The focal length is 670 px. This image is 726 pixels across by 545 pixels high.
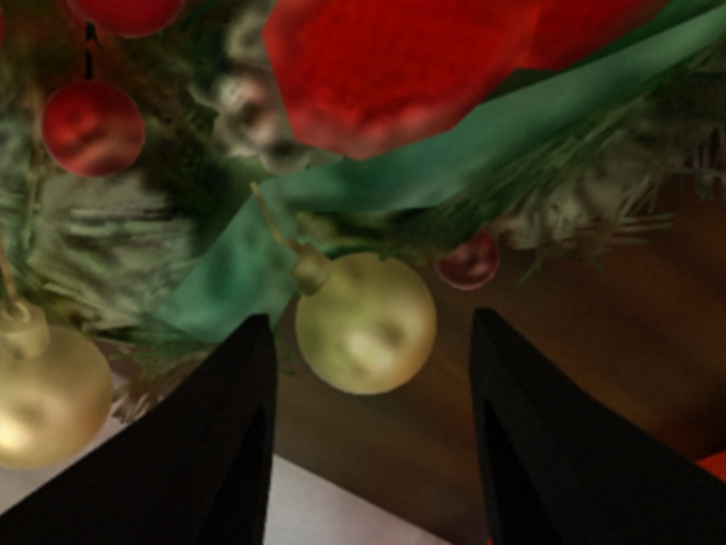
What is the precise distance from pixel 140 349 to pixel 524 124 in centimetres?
8.2

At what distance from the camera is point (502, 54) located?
0.077m

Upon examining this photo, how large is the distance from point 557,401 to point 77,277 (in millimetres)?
73

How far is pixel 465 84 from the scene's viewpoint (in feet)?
0.262

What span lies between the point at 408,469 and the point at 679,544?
0.236 meters

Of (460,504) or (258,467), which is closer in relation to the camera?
(258,467)

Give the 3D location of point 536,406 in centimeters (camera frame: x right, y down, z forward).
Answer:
(1.9, 1.5, 7.4)

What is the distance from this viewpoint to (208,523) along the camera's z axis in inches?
3.75

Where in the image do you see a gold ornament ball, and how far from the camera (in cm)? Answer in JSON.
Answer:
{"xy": [391, 338], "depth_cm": 10.6}

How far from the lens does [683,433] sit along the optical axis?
9.25 inches

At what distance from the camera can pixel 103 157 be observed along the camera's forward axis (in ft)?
0.308

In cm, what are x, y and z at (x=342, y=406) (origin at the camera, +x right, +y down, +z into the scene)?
(-0.8, 5.1, 25.8)

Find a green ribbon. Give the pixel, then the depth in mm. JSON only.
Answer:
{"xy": [220, 300], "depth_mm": 107}

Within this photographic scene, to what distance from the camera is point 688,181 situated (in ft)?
0.548

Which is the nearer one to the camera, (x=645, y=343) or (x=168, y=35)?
(x=168, y=35)

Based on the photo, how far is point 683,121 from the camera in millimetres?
120

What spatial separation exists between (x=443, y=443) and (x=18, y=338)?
0.188 m

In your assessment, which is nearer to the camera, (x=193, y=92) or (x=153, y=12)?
(x=153, y=12)

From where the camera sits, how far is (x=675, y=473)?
6.1cm
